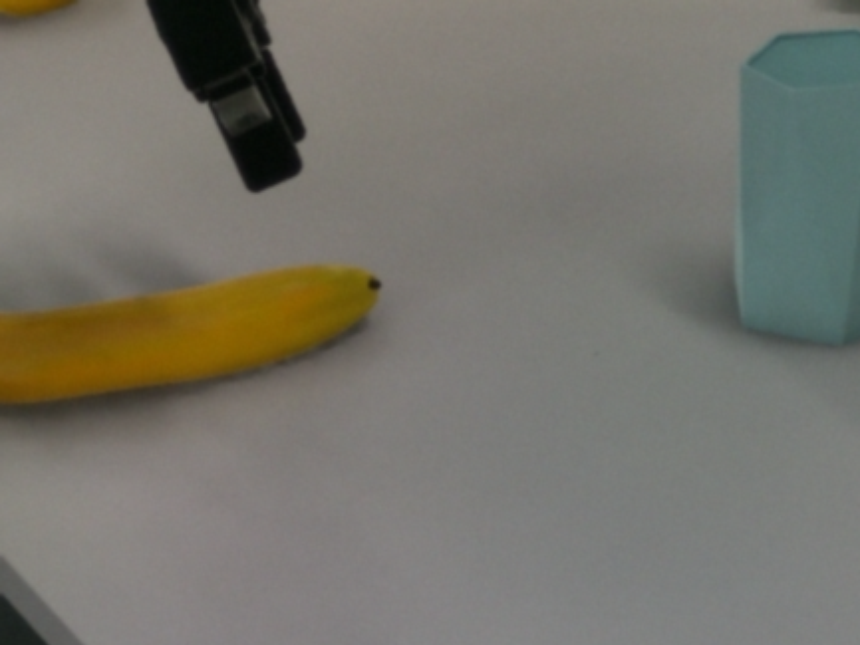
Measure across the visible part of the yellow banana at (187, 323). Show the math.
Actual size ≈ 3.5 cm
Edges: (182, 289), (196, 378)
Size in pixels = √((196 - 182)² + (378 - 289)²) = 90 px
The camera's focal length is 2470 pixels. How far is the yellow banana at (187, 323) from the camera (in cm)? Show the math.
Distance from the camera = focal length · actual size / size in pixels = 2470 · 3.5 / 90 = 96.1 cm
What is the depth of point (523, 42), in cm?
126.3
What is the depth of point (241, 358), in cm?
97.4
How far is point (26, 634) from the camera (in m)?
2.150
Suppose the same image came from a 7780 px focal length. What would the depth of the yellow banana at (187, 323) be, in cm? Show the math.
Distance from the camera = focal length · actual size / size in pixels = 7780 · 3.5 / 90 = 302.6 cm
